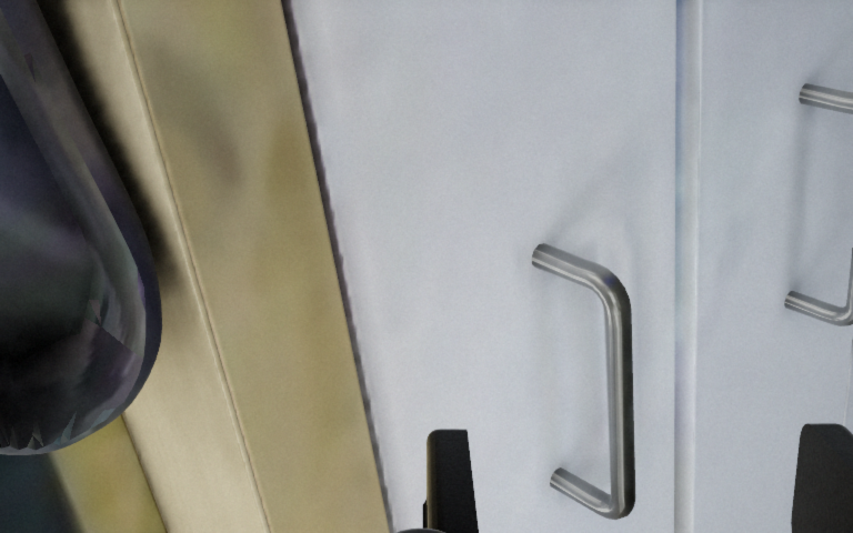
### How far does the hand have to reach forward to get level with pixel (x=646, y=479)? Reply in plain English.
Close to 239 mm.

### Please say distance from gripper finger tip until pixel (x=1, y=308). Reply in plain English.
The fingertips are 158 mm from pixel (x=1, y=308).

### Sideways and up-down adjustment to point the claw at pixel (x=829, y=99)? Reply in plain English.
The move is 127 mm right and 37 mm up.

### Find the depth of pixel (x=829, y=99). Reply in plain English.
I'd say 397 mm.

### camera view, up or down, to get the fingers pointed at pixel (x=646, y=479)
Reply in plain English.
Move the hand down.

